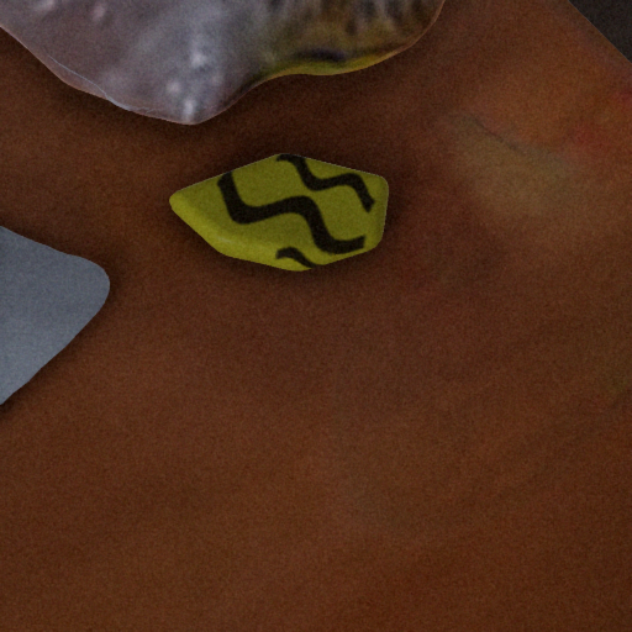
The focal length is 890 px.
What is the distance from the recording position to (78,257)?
0.989ft

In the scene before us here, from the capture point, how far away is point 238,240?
0.981 ft

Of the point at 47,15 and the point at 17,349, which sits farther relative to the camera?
the point at 47,15

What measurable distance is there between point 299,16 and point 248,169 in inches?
2.25

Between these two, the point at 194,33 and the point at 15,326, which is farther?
the point at 194,33

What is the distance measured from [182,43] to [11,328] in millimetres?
115

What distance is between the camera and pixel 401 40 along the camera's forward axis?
1.096ft

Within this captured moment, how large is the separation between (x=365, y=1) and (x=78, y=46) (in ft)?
0.334

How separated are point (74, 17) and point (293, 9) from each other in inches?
3.00

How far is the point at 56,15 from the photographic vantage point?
31.2 cm

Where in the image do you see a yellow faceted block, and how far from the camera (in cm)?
(262, 211), 30.5 cm

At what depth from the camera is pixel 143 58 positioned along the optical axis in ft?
1.025

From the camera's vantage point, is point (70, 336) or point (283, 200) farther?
point (283, 200)

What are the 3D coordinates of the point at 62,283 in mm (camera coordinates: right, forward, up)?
(-84, 295, 11)

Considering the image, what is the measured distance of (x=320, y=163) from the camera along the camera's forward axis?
1.037 ft

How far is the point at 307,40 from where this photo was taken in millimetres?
319

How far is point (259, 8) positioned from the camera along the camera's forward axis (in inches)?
12.29

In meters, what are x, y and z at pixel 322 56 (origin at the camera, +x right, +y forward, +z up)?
(0.002, 0.324, 0.094)
